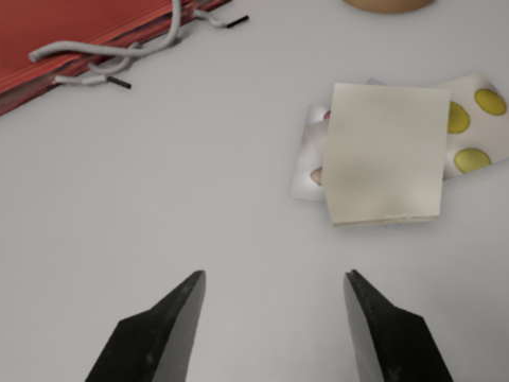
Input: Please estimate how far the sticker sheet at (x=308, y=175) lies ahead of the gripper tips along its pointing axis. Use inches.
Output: About 5.9 in.
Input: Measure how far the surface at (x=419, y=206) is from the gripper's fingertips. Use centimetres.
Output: About 14.4 cm straight-line.
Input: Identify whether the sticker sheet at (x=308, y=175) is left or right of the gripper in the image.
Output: Right, judging by the image.
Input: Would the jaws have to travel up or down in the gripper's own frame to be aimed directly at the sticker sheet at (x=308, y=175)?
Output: To aim directly at the sticker sheet at (x=308, y=175), the end effector must shift, in its own frame, down.
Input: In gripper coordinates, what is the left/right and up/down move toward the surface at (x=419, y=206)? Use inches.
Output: To line the gripper up with the surface at (x=419, y=206) in its own frame, it should move 3.1 in right and 0.9 in down.
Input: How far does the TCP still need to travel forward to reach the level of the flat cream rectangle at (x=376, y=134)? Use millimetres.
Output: The flat cream rectangle at (x=376, y=134) is 162 mm ahead.
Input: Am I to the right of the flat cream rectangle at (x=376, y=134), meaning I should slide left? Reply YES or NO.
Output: NO
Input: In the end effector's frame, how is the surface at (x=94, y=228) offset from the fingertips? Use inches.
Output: In gripper coordinates, the offset from the fingertips to the surface at (x=94, y=228) is 4.4 in left, 1.7 in down and 5.2 in forward.
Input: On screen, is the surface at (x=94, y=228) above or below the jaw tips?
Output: In the camera image, the surface at (x=94, y=228) is above the jaw tips.
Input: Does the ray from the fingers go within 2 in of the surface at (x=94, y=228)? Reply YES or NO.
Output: NO
